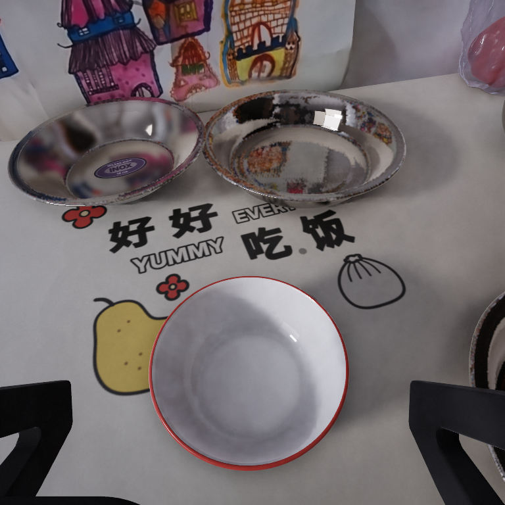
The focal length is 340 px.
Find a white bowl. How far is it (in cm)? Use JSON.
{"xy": [271, 364], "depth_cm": 17.6}
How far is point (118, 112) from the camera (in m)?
0.316
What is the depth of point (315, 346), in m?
0.171
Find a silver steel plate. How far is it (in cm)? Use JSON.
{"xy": [46, 163], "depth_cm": 27.8}
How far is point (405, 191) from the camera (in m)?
0.270
